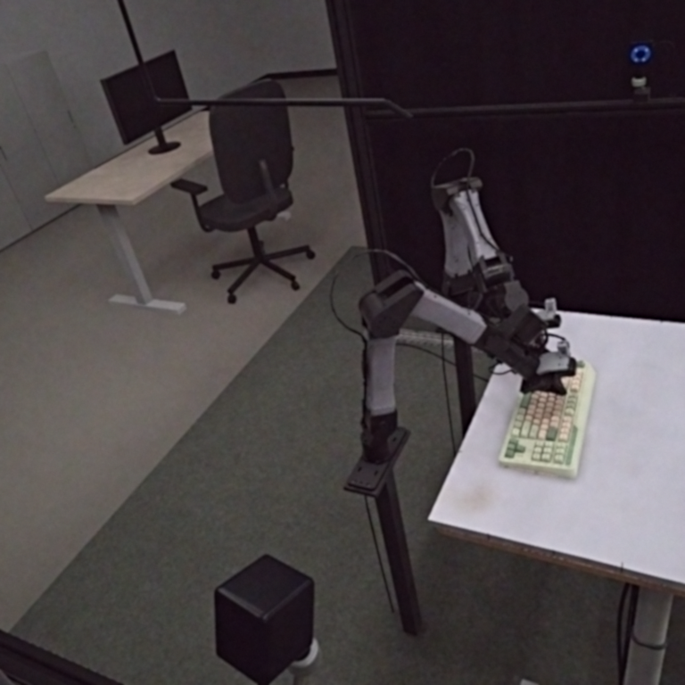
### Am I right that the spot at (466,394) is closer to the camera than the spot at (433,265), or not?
Yes.

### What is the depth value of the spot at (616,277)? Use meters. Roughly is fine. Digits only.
2.7

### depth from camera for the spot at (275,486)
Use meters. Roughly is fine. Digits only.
2.4

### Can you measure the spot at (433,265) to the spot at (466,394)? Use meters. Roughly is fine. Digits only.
1.1

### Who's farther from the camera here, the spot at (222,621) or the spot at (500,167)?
spot at (500,167)

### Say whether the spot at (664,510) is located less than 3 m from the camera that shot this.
Yes.

